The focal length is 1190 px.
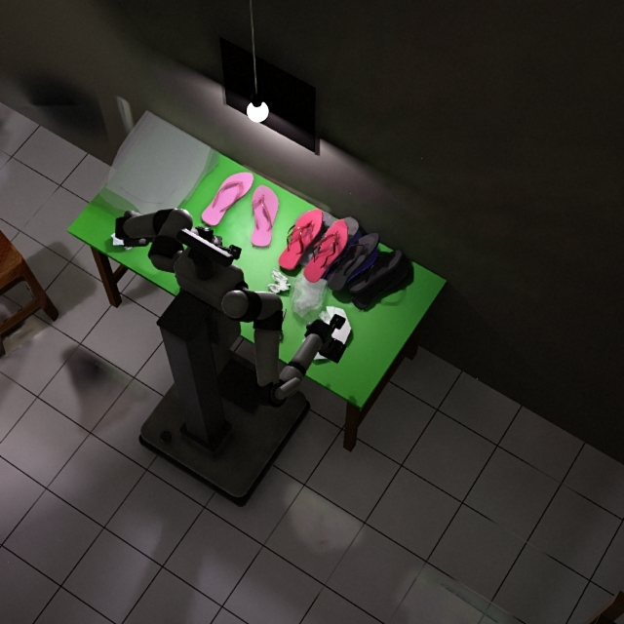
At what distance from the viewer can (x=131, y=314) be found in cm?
485.4

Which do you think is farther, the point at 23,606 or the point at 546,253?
the point at 23,606

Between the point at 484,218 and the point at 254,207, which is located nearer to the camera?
the point at 484,218

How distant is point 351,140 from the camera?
3816 mm

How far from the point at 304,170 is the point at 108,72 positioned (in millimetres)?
879

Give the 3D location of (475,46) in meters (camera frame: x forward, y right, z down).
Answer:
(3.077, 0.424, -0.689)

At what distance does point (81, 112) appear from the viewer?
4874 millimetres

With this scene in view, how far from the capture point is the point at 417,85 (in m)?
3.362

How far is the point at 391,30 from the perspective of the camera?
10.593 feet

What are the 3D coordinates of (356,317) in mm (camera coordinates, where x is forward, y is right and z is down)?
(4143, 155, 19)

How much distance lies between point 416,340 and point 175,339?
1.351 m

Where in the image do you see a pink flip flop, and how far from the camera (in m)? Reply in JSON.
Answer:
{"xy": [317, 270], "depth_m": 4.174}

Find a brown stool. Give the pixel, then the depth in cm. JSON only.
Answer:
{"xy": [16, 264], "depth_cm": 440.7}

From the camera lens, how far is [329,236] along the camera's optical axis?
414.9 cm

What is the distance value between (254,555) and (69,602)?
2.291 ft

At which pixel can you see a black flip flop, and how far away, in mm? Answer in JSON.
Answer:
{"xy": [363, 251], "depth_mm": 4173}

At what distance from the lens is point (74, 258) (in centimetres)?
496.2

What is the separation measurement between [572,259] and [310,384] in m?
1.433

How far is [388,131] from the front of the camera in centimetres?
364.2

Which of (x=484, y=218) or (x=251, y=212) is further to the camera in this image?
(x=251, y=212)
